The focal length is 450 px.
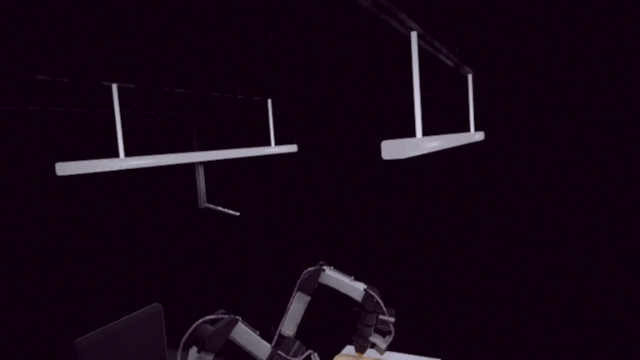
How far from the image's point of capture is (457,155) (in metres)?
2.49

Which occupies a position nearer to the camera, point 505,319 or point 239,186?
point 505,319

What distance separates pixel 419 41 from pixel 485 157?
1.60 meters

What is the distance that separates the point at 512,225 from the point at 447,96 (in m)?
0.78

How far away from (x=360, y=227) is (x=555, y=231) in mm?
1077

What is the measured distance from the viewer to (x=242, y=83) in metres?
1.88

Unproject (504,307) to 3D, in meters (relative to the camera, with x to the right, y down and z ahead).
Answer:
(1.007, 0.698, 2.434)

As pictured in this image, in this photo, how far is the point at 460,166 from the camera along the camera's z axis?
2485 mm

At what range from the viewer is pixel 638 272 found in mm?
2186

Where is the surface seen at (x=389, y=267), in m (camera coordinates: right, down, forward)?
(0.424, 0.535, 2.717)

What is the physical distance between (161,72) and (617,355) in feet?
8.23

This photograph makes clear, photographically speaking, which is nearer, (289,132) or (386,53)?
(386,53)

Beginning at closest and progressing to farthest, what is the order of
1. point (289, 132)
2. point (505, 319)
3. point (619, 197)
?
point (619, 197) < point (505, 319) < point (289, 132)

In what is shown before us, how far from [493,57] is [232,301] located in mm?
2393

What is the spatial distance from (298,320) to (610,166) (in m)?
1.67

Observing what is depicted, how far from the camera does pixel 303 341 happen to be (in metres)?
3.07

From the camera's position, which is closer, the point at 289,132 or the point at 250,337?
the point at 250,337

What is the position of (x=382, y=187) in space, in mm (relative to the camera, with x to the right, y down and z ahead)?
(374, 43, 2686)

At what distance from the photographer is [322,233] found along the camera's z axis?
2915 millimetres

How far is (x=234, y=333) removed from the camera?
1.37m

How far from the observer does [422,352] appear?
8.877 ft

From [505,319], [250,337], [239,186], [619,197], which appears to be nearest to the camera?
[250,337]

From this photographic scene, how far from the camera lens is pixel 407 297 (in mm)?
2710
